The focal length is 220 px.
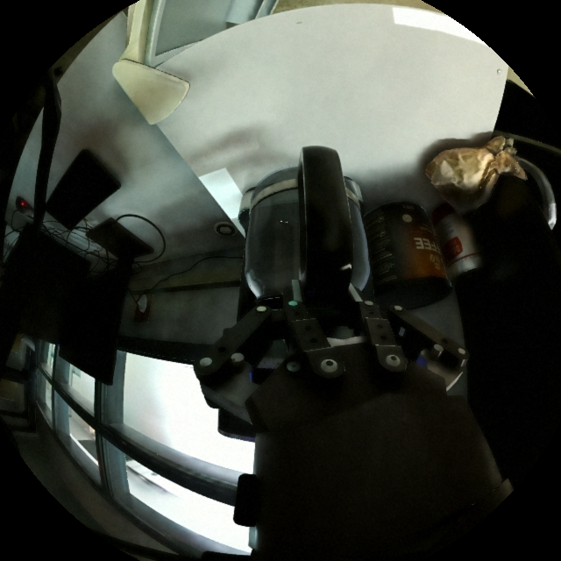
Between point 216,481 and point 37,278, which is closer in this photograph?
point 216,481

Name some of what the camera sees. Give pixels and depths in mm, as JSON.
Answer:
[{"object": "small jar", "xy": [457, 246], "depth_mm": 284}, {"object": "black keyboard", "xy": [94, 184], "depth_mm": 396}, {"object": "crumpled bag", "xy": [467, 181], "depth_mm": 199}, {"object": "computer monitor", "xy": [95, 334], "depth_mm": 456}]

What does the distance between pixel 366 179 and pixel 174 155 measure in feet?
1.320

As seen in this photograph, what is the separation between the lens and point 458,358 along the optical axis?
7.5 centimetres

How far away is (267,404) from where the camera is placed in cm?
6.4

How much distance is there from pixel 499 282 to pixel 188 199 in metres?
0.733

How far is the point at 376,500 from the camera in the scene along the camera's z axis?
0.77 inches

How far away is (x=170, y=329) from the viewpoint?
0.755 meters

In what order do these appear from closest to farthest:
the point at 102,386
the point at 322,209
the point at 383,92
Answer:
the point at 322,209 < the point at 383,92 < the point at 102,386

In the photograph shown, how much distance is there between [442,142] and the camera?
0.204 m

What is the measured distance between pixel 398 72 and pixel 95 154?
0.628 m

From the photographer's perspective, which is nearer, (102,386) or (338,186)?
(338,186)

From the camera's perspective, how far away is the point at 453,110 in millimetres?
152

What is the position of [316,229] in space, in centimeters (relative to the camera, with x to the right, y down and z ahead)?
(2.2, -3.1, 12.9)

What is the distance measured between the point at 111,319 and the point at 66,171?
45.7 centimetres

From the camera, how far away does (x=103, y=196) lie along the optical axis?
44.3 centimetres

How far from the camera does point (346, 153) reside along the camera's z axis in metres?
0.261

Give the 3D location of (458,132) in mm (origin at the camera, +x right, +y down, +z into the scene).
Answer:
(253, -209, 179)
